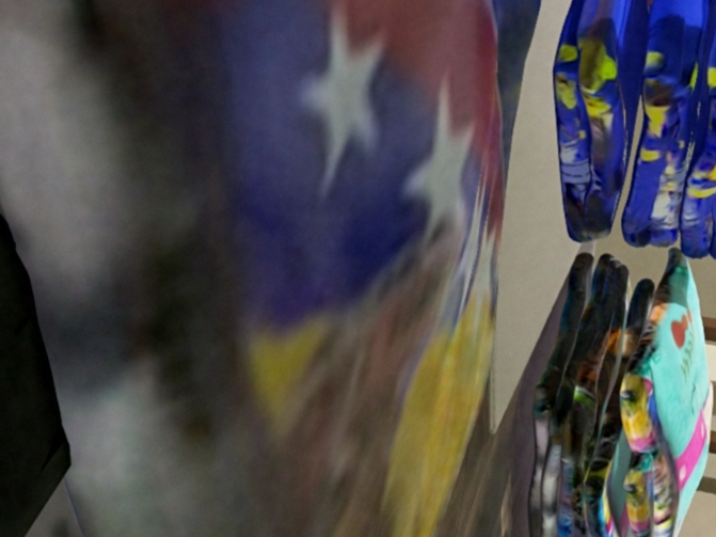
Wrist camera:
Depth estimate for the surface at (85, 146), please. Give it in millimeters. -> 57
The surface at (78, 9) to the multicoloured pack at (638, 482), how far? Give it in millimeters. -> 496
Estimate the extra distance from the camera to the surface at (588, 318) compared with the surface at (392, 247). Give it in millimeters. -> 467
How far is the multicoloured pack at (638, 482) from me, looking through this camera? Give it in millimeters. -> 485
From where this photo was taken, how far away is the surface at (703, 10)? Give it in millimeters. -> 429
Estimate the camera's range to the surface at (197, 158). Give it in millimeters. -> 62
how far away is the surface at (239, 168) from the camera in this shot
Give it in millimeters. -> 67
